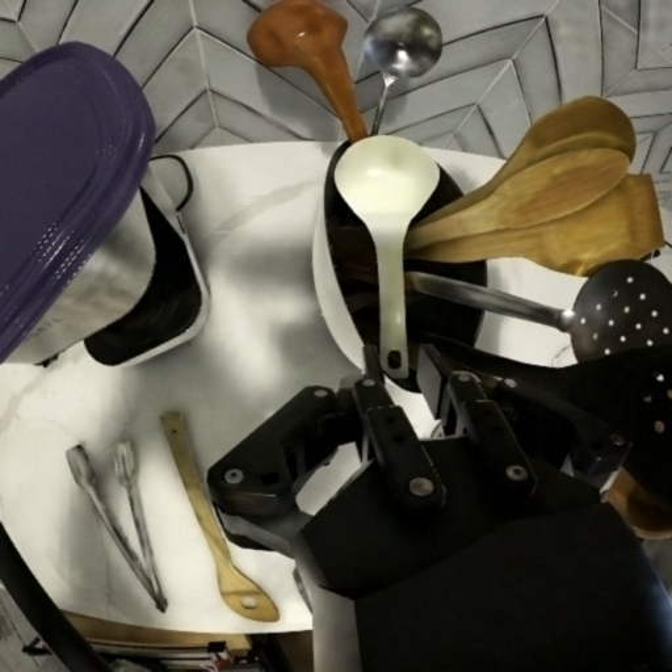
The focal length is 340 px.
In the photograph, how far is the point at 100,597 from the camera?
29.1 centimetres

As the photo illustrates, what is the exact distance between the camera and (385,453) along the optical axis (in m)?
0.08

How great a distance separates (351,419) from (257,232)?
30.2 centimetres

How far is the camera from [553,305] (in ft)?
1.37

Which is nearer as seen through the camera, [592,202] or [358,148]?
[592,202]

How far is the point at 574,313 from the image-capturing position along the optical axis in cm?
16.9

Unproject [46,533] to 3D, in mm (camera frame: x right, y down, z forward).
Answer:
(-395, 270, 289)

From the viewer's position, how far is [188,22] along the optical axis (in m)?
0.18

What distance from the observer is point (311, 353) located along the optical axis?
14.32 inches

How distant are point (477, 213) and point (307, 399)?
0.592 ft

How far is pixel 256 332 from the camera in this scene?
14.06 inches

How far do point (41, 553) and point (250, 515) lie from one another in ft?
1.70

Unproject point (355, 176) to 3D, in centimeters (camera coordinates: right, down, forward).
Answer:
(1.6, -13.1, 26.0)

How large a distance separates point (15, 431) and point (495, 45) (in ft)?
2.33

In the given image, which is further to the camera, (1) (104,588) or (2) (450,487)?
(1) (104,588)

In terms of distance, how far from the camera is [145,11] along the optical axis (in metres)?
0.15

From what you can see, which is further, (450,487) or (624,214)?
(624,214)
